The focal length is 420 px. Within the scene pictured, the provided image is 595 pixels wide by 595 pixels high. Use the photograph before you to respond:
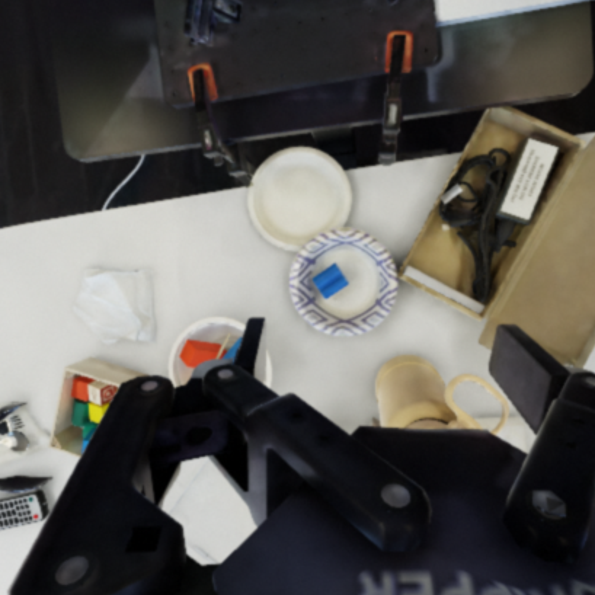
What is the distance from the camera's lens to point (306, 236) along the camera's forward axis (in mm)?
618

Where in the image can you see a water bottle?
(415, 394)

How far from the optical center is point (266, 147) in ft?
4.461

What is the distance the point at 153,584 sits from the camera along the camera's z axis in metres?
0.065

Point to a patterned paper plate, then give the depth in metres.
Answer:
(380, 268), 0.596 metres

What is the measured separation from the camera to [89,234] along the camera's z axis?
67.7 centimetres

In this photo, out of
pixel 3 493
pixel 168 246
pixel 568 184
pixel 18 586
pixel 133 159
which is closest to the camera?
pixel 18 586

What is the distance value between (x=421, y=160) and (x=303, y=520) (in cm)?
58.6

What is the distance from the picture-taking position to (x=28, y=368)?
721mm

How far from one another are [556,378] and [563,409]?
0.031m

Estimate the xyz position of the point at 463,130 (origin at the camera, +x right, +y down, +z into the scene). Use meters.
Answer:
(0.511, -0.516, 1.258)

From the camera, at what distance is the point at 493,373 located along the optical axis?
6.18 inches

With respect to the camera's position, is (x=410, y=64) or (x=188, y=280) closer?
(x=410, y=64)

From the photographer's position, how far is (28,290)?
70.5cm

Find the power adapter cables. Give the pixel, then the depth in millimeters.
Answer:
(533,159), 531 millimeters

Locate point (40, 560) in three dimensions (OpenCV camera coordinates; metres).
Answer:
(-0.038, 0.039, 0.065)

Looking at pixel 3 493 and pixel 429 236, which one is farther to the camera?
pixel 3 493

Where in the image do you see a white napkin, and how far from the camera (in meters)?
(127, 296), 0.666 meters

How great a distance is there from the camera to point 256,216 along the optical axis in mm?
615

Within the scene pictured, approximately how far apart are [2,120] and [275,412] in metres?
1.875

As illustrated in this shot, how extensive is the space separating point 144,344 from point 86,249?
7.04 inches
